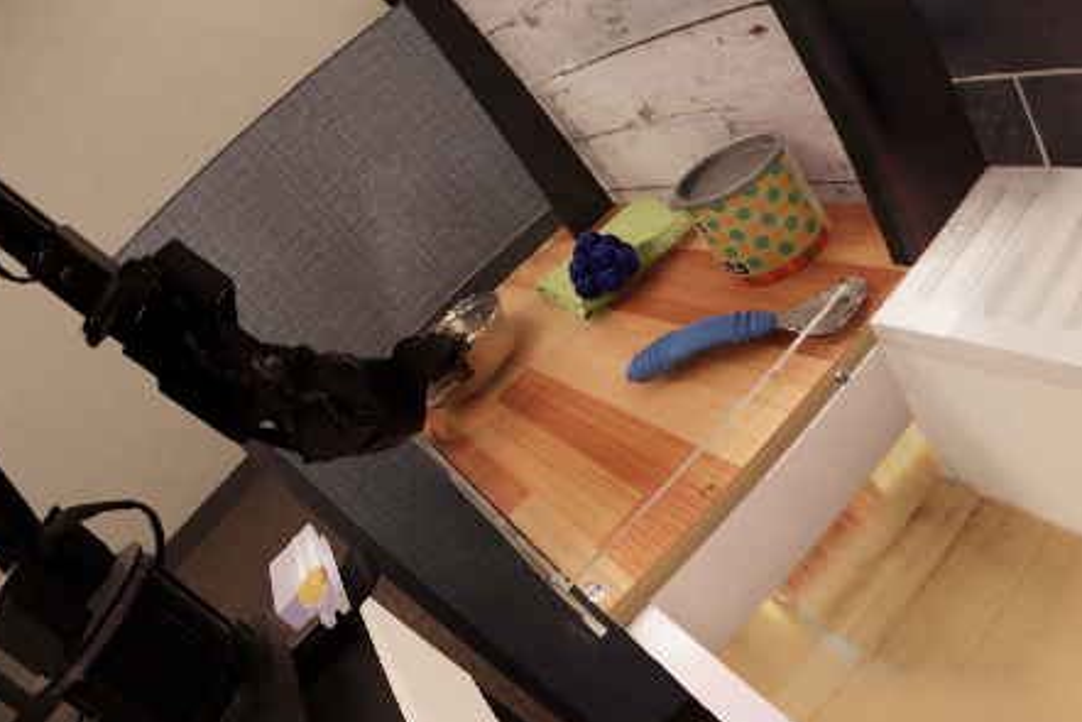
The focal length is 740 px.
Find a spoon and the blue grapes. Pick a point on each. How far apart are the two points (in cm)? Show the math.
Spoon: at (669, 351), depth ≈ 34.2 cm
Blue grapes: at (615, 265), depth ≈ 43.5 cm
Difference in the image plane ≈ 6.2 cm
Depth difference = 43.5 − 34.2 = 9.3 cm
Total distance = √(difference in the image plane² + depth difference²) = √(6.2² + 9.3²) = 11.2 cm
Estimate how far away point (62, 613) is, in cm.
30.2
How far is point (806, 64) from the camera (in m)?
0.253
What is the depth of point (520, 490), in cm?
37.3
